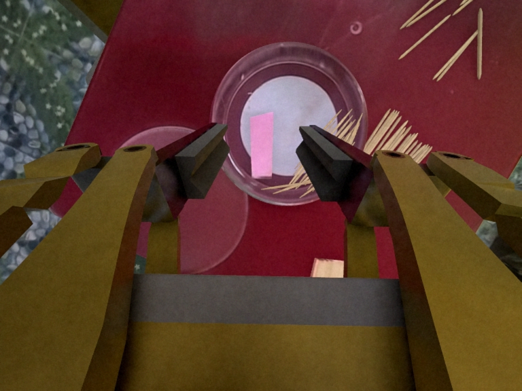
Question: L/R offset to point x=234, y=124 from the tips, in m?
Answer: 0.028m to the left

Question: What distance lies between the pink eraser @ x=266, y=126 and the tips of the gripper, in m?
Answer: 0.025m

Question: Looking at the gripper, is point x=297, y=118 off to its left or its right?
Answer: right

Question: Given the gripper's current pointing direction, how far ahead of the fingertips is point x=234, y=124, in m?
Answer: 0.036m

